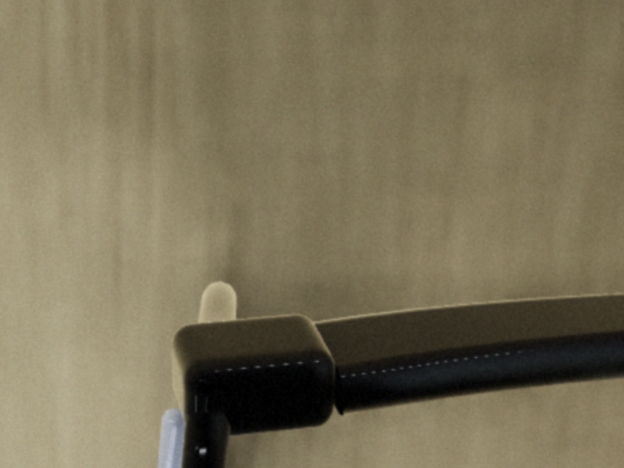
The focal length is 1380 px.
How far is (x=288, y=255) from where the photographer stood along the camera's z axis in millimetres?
144

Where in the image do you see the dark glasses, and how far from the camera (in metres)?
(558, 339), 0.097 metres

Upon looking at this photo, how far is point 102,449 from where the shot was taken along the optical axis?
151mm

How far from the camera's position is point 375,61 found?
0.136m

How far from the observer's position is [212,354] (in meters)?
0.092

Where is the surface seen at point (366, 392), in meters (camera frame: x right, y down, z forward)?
(0.004, 0.011, 0.093)

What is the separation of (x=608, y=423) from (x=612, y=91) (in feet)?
0.127

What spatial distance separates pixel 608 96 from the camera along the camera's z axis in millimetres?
140

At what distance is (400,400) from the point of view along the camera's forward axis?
0.311ft

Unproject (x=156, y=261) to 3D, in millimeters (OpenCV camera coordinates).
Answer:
(-16, 3, 142)

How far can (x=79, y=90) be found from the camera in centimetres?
13.4

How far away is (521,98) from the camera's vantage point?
0.139 m
